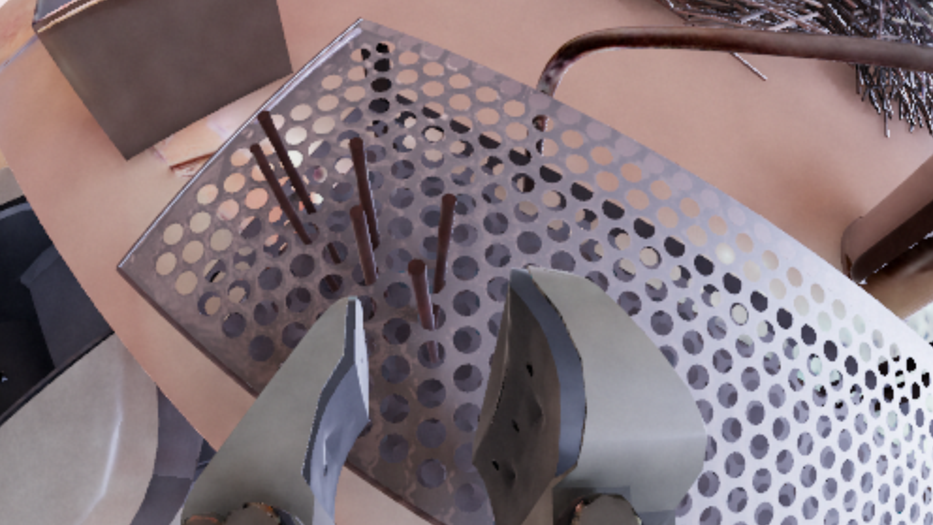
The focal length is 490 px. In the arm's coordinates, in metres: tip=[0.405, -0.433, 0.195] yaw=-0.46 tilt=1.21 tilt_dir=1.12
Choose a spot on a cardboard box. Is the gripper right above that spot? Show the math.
Cardboard box: at (143, 29)
Spot straight below the gripper: (431, 396)
Error right in the picture ≈ -0.151 m
Error up in the picture ≈ 0.163 m
Picture right, in the arm's axes = (cos(yaw), sin(yaw)) = (cos(-0.46), sin(-0.46)) = (0.896, -0.444)
Picture up, in the arm's axes = (-sin(yaw), cos(yaw)) = (0.444, 0.896)
Move = error right × picture right + error up × picture up = -0.151 × (0.896, -0.444) + 0.163 × (0.444, 0.896) = (-0.063, 0.213) m
Goal = tip + move = (0.405, -0.433) + (-0.063, 0.213) = (0.342, -0.220) m
Length of the move = √((-0.063)² + 0.213²) = 0.222 m
Lined up (within 0.02 m)? 0.222 ≥ 0.02, so no
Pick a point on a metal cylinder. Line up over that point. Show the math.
Metal cylinder: at (892, 266)
Spot straight below the gripper: (431, 396)
Error right in the picture ≈ 0.260 m
Error up in the picture ≈ 0.044 m
Picture right, in the arm's axes = (cos(yaw), sin(yaw)) = (cos(-0.46), sin(-0.46)) = (0.896, -0.444)
Picture up, in the arm's axes = (-sin(yaw), cos(yaw)) = (0.444, 0.896)
Move = error right × picture right + error up × picture up = 0.260 × (0.896, -0.444) + 0.044 × (0.444, 0.896) = (0.252, -0.076) m
Goal = tip + move = (0.405, -0.433) + (0.252, -0.076) = (0.657, -0.509) m
Length of the move = √(0.252² + (-0.076)²) = 0.263 m
Lined up before moving (within 0.02 m)? 0.263 ≥ 0.02, so no
